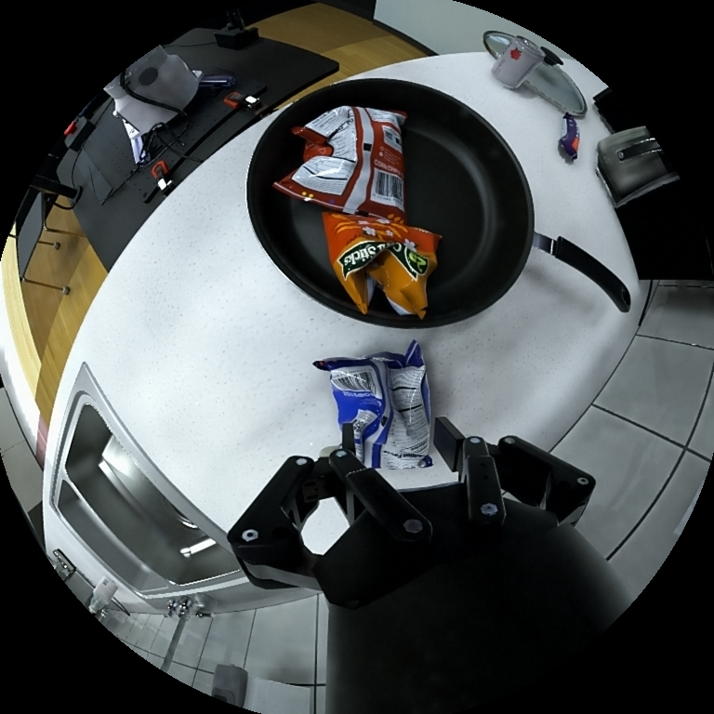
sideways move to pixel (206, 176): Left: 20.0 centimetres
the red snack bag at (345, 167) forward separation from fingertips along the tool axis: 5.0 centimetres
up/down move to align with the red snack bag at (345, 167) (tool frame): Up: 20.8 centimetres
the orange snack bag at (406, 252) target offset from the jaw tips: Right: 1.3 centimetres, then up: 12.2 centimetres, then forward: 2.7 centimetres
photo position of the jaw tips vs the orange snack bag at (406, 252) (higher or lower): Lower
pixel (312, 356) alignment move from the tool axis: Left: 6.5 centimetres, then up: 3.4 centimetres
